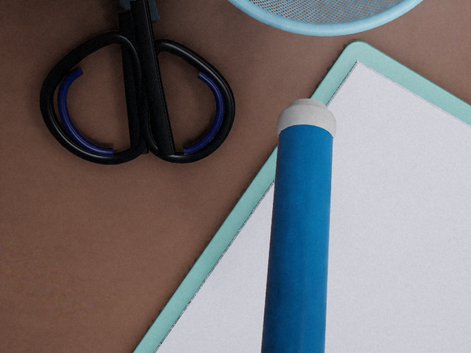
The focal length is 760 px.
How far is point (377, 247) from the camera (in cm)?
41.3
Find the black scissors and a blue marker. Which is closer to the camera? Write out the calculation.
Black scissors: at (146, 82), depth ~ 35.0 cm
Blue marker: at (303, 214), depth ~ 17.7 cm
Comparison: 17.7 < 35.0
Answer: blue marker
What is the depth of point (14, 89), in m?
0.352
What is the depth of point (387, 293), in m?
0.429
